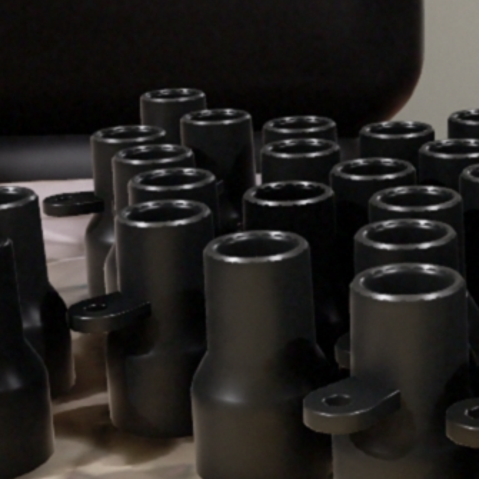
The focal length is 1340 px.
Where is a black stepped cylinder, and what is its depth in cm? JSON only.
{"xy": [258, 408], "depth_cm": 22.8}
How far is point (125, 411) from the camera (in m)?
0.256
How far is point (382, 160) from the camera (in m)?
0.295
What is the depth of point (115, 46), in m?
0.522
